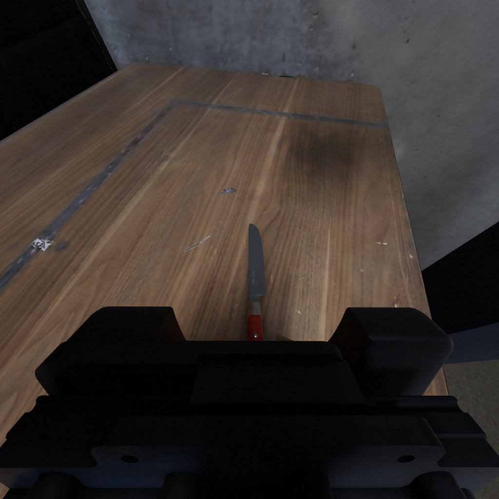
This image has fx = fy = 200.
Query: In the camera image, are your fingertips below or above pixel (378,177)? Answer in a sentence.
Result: In the camera image, the fingertips are below pixel (378,177).
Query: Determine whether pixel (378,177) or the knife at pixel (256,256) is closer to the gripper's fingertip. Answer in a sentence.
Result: It's the knife.
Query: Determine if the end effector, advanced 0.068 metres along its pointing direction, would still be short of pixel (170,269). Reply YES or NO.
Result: YES.
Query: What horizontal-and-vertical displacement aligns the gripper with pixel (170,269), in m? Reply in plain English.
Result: Needs 0.096 metres left and 0.001 metres up to point at pixel (170,269).
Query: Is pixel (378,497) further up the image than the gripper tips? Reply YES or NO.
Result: NO.
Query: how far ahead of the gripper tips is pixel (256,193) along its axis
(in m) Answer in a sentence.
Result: That'd be 0.212 metres.
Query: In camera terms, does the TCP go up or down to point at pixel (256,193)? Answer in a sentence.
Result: Camera frame says up.
